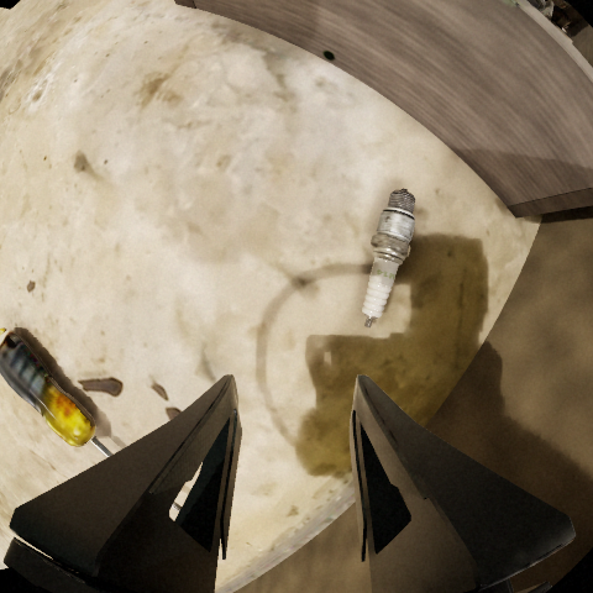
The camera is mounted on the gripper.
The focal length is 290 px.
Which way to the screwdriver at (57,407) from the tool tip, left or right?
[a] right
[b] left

[b]

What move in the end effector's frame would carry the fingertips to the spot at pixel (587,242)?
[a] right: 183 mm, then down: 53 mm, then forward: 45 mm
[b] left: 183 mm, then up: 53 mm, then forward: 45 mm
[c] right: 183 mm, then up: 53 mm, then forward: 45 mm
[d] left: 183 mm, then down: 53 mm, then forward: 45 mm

[c]

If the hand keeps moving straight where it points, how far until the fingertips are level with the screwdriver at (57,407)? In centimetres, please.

1.5 cm

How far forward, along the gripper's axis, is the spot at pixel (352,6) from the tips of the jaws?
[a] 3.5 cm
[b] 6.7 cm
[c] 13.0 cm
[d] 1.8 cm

[b]

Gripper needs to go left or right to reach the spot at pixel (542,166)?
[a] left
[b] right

[b]

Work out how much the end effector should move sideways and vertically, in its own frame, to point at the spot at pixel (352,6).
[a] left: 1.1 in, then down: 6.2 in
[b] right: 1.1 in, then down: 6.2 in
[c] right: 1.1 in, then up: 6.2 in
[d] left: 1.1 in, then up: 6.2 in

[c]

